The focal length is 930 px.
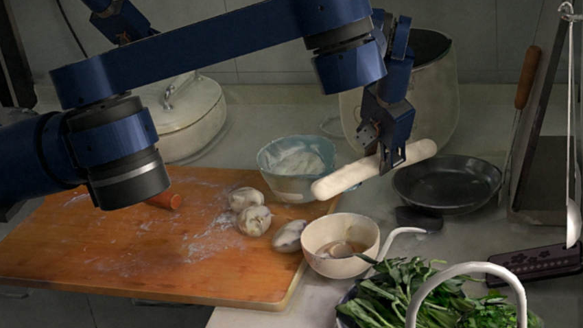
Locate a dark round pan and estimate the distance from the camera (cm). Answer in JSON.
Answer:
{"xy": [424, 182], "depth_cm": 180.6}

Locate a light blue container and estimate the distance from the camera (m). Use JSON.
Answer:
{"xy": [295, 143], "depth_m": 1.841}

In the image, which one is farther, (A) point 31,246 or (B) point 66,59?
(B) point 66,59

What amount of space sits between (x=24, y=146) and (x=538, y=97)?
0.816 m

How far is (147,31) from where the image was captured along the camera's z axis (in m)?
1.868

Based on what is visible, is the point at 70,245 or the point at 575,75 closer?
the point at 70,245

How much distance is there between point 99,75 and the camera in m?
1.015

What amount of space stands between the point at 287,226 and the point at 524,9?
2.339 feet

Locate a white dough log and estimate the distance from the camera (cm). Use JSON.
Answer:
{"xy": [349, 173], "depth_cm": 154.6}

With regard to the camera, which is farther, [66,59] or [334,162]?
[66,59]

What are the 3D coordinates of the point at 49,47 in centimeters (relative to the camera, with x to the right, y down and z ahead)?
(-58.3, -28.0, 228.2)

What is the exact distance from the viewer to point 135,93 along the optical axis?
2046mm

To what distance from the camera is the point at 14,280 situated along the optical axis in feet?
5.555

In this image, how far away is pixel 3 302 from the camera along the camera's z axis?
192.4 cm

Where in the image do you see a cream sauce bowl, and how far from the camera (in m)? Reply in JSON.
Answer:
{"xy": [360, 231], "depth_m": 1.636}

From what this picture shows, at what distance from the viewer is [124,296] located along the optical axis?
1.625m

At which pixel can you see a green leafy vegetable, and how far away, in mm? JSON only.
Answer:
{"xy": [347, 310], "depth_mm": 1438}

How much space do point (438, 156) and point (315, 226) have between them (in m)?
0.347

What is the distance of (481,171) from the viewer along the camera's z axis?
1.794 metres

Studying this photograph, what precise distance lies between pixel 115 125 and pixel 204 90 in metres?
1.045

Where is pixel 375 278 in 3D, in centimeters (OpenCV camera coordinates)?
(13.8, 18.8, 152.9)

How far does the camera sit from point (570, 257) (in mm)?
1467
